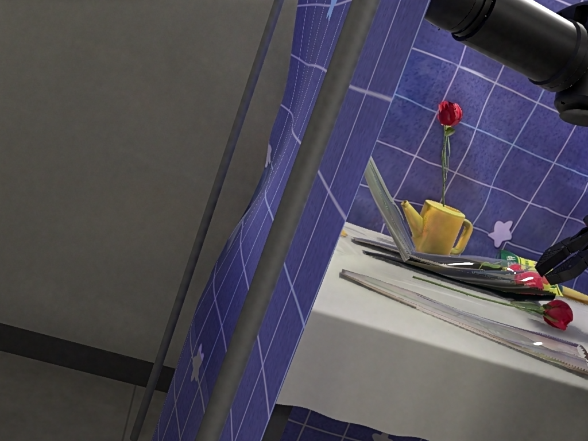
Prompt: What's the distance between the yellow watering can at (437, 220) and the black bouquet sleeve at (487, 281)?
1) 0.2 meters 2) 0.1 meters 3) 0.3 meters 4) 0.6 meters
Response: 1

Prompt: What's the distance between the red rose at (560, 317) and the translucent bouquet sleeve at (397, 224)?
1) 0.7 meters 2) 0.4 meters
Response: 2

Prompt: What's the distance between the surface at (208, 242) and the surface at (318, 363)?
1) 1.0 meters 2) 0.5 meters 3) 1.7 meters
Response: 1

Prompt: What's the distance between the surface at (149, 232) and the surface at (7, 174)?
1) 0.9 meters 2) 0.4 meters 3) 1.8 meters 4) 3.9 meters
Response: 2

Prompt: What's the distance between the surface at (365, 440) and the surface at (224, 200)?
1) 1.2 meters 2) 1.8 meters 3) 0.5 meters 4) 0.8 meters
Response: 4

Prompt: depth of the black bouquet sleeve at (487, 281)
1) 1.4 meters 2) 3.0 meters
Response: 1

